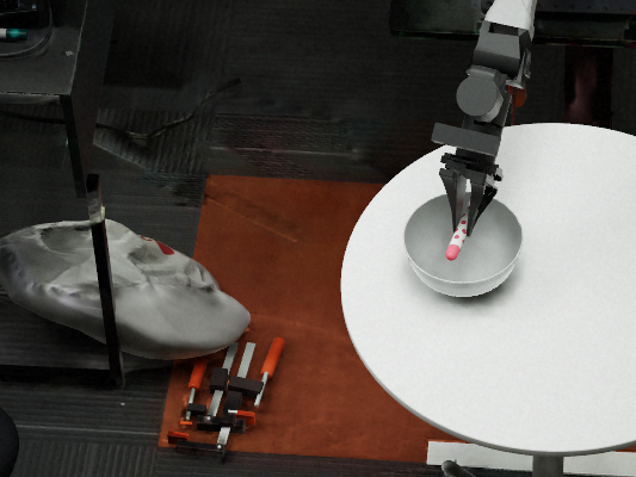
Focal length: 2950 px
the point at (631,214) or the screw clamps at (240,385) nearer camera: The point at (631,214).
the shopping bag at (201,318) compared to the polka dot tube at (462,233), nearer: The polka dot tube.
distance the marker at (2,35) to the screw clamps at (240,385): 2.6 feet.
